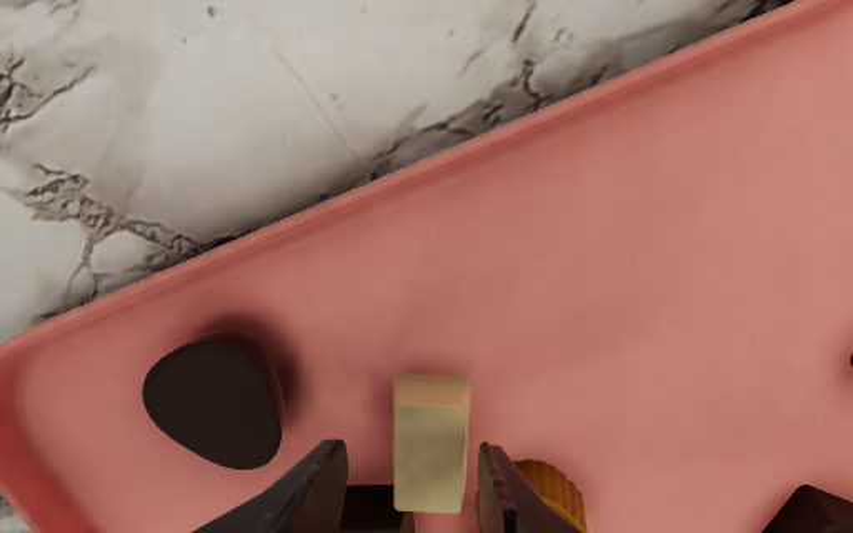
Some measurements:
[request] What would you say the width of the white chocolate at pixel (417,400) is?
[reply] 0.019 m
[request] What would you say the width of the dark chocolate at pixel (207,402) is?
[reply] 0.035 m
[request] Along the viewing direction, how far away is the white chocolate at pixel (417,400)?
[reply] 0.152 m
[request] How far does the white chocolate at pixel (417,400) extend at its longest?
[reply] 0.037 m
